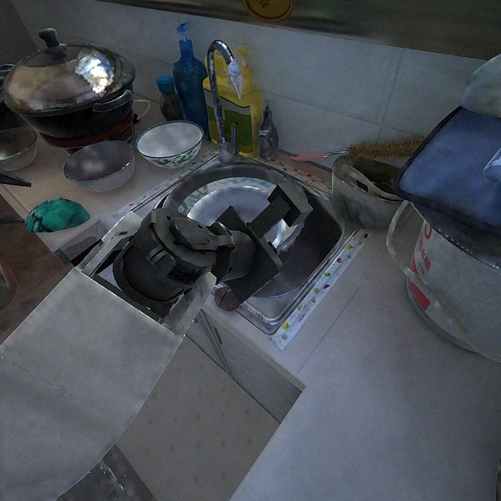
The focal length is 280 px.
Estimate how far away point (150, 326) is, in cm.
20.0
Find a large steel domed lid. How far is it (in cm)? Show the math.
Pixel: (76, 73)
Edges: (15, 64), (114, 97)
Size in the image = sqrt((114 - 15)**2 + (97 - 64)**2) = 104 px
True size ~ 25.4 cm
Distance from the camera = focal length * true size / size in the image = 280 * 25.4 / 104 = 68.4 cm
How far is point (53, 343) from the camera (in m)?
0.170
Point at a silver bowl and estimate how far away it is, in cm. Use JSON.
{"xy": [102, 174], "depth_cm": 81.0}
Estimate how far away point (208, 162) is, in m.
0.814
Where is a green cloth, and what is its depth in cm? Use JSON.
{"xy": [70, 210], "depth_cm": 70.9}
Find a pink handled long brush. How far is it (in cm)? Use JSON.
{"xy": [381, 152], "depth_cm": 56.6}
